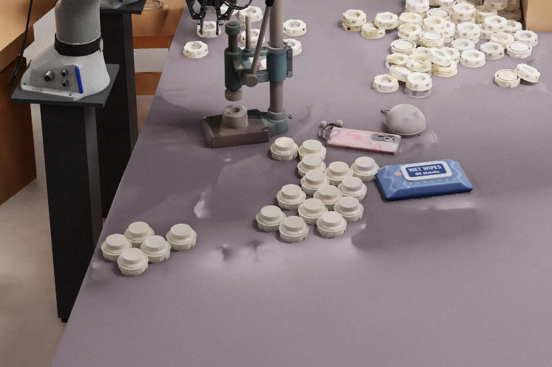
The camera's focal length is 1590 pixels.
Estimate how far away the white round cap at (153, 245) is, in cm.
340.7
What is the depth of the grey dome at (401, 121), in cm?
377.6
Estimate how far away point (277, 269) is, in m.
3.345
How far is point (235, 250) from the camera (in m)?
3.408
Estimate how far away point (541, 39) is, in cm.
421.1
